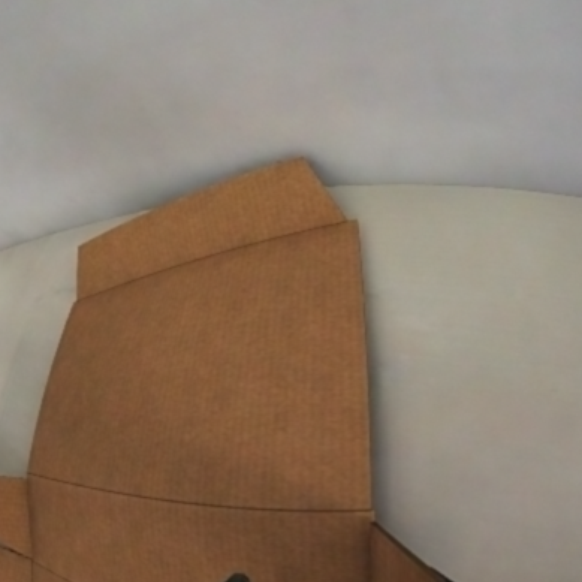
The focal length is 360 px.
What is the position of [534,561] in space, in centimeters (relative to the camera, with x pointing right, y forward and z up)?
(10.9, 10.1, -11.7)

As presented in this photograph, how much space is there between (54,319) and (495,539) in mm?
432

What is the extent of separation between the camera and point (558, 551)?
98 mm

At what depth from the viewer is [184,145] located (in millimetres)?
267

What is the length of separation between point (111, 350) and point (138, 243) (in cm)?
9.5

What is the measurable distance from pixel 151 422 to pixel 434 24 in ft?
0.902

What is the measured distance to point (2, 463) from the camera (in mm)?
276

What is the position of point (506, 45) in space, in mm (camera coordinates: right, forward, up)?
(102, 130, 128)

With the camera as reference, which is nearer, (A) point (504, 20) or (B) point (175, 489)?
(A) point (504, 20)

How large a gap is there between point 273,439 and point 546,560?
0.491ft

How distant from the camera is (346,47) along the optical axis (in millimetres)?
165

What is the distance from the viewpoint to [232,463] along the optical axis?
17.0 cm

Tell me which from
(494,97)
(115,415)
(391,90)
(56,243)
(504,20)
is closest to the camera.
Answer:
(504,20)

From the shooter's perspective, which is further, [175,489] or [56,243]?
[56,243]

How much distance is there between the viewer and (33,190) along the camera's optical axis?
14.65 inches

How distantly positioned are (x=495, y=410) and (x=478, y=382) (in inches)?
0.68

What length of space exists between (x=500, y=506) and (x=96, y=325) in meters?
0.325

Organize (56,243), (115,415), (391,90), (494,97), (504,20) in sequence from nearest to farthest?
1. (504,20)
2. (494,97)
3. (391,90)
4. (115,415)
5. (56,243)

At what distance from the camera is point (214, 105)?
0.225 meters

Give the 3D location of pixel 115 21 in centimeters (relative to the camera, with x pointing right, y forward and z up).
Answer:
(-11.2, 16.9, 17.5)

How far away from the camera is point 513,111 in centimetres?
16.0

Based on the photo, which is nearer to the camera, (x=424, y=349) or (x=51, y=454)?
(x=424, y=349)

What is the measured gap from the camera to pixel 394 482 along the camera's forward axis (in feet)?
0.486
